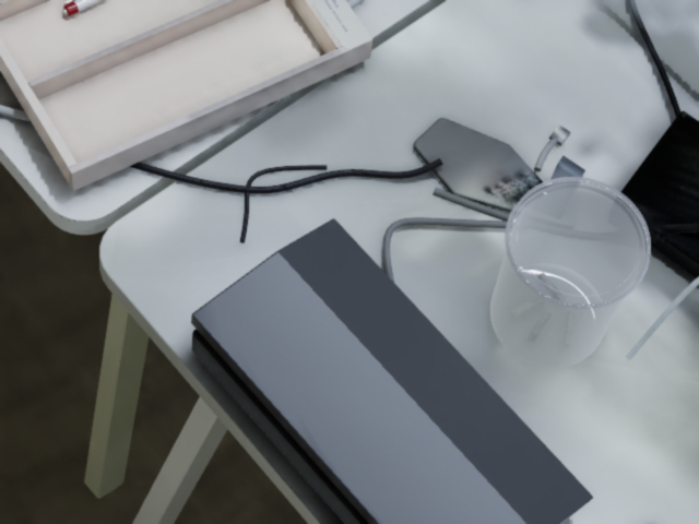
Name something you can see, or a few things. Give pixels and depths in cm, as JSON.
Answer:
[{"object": "dark grey box", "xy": [335, 386], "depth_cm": 168.4}, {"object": "translucent container", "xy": [583, 234], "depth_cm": 166.8}]

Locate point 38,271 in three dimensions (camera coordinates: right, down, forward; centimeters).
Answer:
(-35.9, 1.1, 255.9)

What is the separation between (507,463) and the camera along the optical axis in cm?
167.4

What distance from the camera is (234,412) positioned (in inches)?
67.90

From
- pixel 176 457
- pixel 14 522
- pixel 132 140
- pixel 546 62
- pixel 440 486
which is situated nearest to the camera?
pixel 440 486

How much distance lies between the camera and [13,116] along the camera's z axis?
181.7 centimetres

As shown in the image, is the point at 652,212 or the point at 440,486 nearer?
the point at 440,486

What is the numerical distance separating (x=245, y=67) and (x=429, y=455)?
0.391m

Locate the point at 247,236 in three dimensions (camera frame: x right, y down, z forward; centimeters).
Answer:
(-8.3, -2.1, 179.5)

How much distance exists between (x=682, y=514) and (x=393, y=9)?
504mm

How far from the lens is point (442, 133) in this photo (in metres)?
1.847

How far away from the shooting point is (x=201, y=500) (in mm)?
2452

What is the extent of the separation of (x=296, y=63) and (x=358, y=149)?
9.1cm

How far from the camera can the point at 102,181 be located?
1.805m

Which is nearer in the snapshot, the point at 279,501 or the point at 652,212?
the point at 652,212

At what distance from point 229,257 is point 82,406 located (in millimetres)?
752

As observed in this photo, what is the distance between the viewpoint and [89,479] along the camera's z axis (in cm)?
243.2

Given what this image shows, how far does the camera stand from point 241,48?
1864 mm
